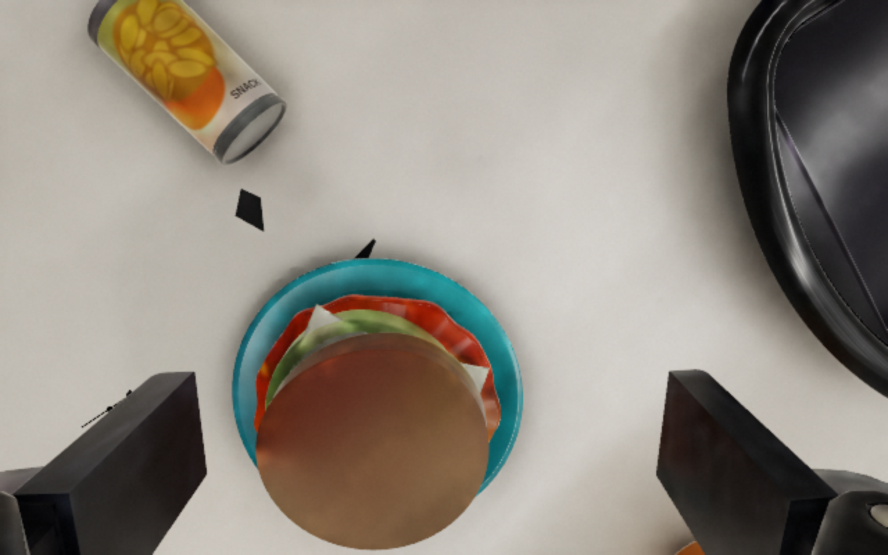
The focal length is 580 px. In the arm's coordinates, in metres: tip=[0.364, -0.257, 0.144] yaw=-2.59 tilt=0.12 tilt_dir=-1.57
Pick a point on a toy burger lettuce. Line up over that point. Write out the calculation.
Toy burger lettuce: pixel (364, 319)
Where the gripper would land: (422, 317)
Offset right in the image ≈ -0.018 m
Offset up in the image ≈ 0.002 m
Image right, in the arm's axes = (cos(yaw), sin(yaw)) = (cos(-2.59), sin(-2.59)) = (-0.852, -0.524)
Image up, in the arm's axes = (-sin(yaw), cos(yaw)) = (0.524, -0.852)
Move = offset right × image right + offset up × image up = -0.018 × (-0.852, -0.524) + 0.002 × (0.524, -0.852) = (0.016, 0.008) m
Goal = tip + move = (0.364, -0.257) + (0.016, 0.008) = (0.380, -0.249) m
Length of the move = √(0.016² + 0.008²) = 0.018 m
Lined up to begin with (within 0.02 m)? 0.018 < 0.02, so yes
